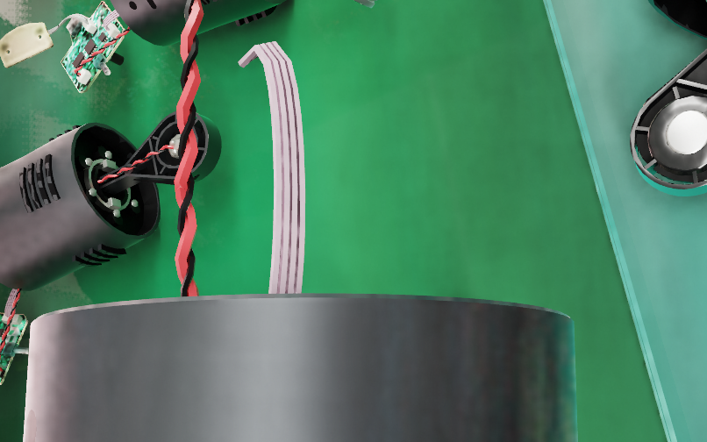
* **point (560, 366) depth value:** 7 cm
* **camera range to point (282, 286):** 9 cm
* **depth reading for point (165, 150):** 33 cm
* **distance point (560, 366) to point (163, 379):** 3 cm
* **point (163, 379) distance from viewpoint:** 6 cm
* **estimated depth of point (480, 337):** 6 cm
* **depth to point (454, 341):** 6 cm
